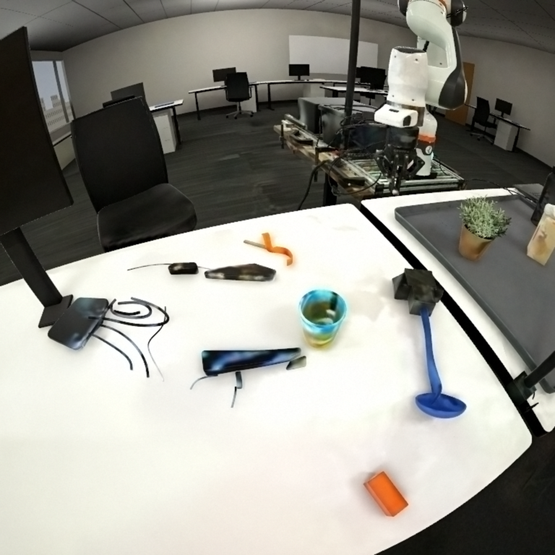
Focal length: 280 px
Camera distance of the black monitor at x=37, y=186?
0.316 m
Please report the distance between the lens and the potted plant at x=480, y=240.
0.511 m
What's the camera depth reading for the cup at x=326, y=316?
0.463 m
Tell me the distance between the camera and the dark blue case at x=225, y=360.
0.411 m
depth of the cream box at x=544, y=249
0.526 m
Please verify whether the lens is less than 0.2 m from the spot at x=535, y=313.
no
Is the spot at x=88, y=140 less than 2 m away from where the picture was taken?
yes
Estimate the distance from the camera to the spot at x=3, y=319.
0.487 m
